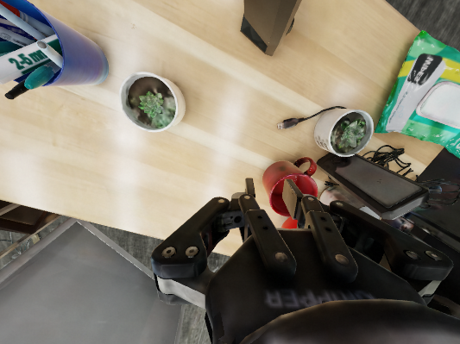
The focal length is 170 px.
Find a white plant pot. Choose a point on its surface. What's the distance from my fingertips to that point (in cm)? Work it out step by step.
Where the fingertips would meet: at (267, 187), depth ≈ 16.8 cm
White plant pot: at (166, 106), depth ≈ 25.9 cm
Forward = object depth − fingertip depth = 25.9 − 16.8 = 9.1 cm
Right of the fingertips ≈ -14.3 cm
Down from the fingertips ≈ -11.7 cm
Distance = √(forward² + right² + down²) = √(9.1² + (-14.3)² + (-11.7)²) = 20.6 cm
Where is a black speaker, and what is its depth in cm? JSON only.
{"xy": [374, 180], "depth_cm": 25.1}
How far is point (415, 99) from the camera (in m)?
0.309
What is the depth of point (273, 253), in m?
0.068
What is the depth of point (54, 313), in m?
0.837
